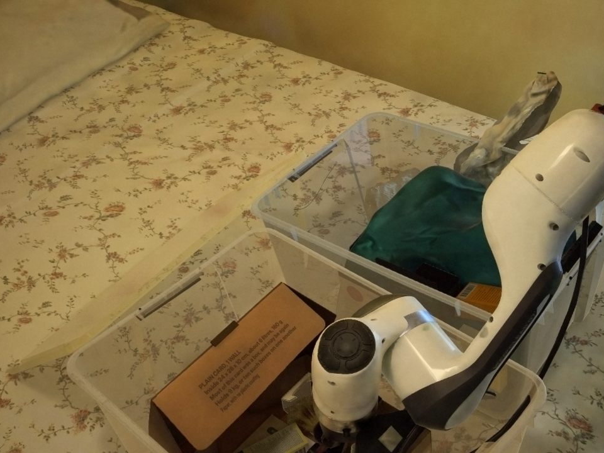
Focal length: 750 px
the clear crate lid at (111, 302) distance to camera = 1.22 m
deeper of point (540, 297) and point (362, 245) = point (362, 245)
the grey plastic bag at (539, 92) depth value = 1.30 m
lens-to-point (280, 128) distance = 1.90 m
